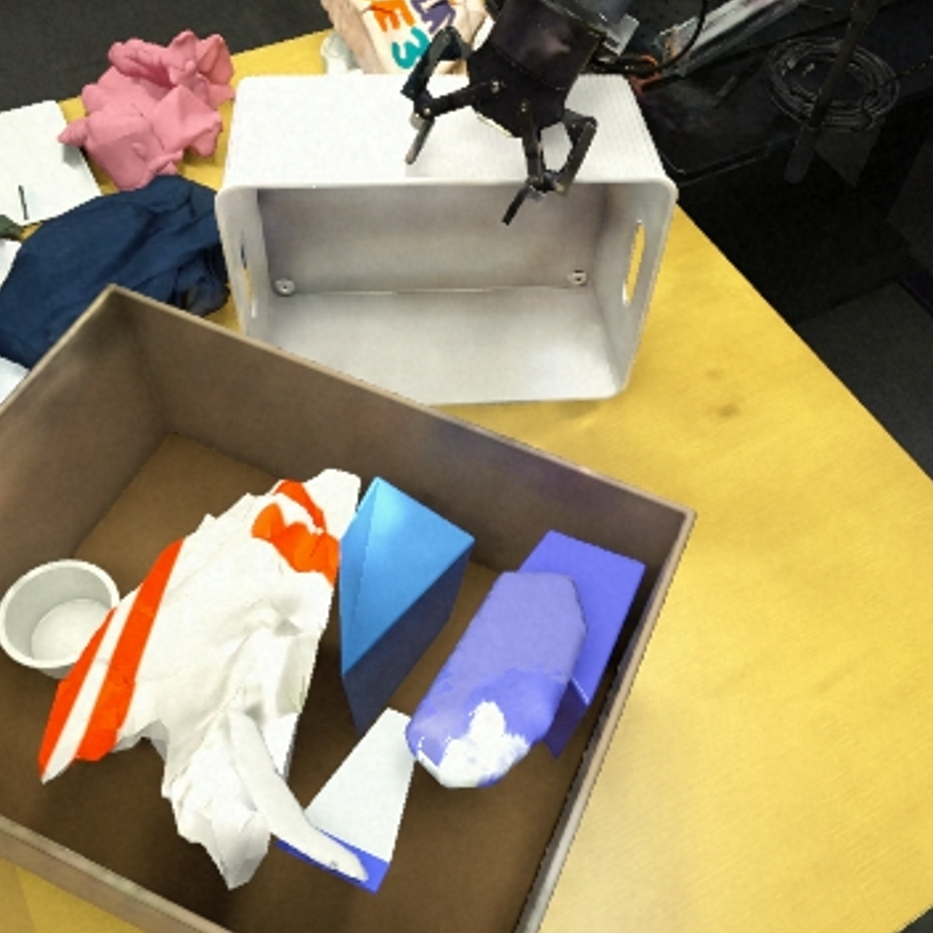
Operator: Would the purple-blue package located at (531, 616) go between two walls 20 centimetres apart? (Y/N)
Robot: Y.
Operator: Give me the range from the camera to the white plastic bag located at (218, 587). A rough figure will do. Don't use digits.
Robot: Seventy centimetres.
